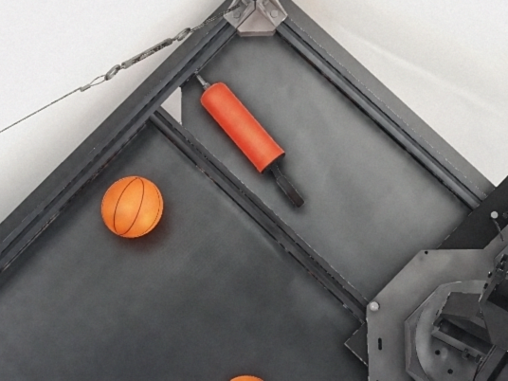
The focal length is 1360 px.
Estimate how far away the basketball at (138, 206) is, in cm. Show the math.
Real size ≈ 6.6 cm
Edges: (101, 206), (162, 206)
Apparent size = 162 − 101 = 61 px
Depth = focal length × real size / apparent size = 1360 × 6.6 / 61 = 147.1 cm
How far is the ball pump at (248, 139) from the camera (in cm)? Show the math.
Real size ≈ 3.3 cm
Edges: (239, 147), (262, 127)
Apparent size = √((262 − 239)² + (147 − 127)²) = 30 px
Depth = focal length × real size / apparent size = 1360 × 3.3 / 30 = 149.6 cm
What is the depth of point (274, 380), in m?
1.473
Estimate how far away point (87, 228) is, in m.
1.518
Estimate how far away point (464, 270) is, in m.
1.450
